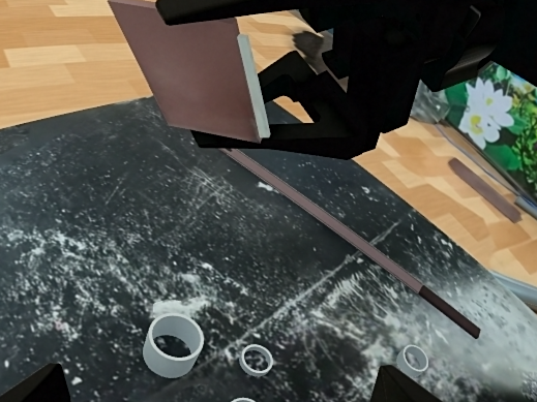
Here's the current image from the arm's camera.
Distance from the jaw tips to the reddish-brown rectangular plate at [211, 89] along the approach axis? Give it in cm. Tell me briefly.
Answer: Looks like 11 cm.
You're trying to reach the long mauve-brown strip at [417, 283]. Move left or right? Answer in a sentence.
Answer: For the long mauve-brown strip at [417, 283], it's right.
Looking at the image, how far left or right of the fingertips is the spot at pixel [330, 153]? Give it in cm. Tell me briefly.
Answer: From here, 5 cm to the right.
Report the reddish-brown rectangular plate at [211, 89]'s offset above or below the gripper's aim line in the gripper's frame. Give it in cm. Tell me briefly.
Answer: Looks like 5 cm up.
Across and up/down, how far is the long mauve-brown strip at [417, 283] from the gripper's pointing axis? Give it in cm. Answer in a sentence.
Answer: Move 15 cm to the right and 10 cm down.
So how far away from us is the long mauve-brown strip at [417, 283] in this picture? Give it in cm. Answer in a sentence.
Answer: The depth is 33 cm.
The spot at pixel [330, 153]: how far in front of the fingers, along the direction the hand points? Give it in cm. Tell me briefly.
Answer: Approximately 14 cm.
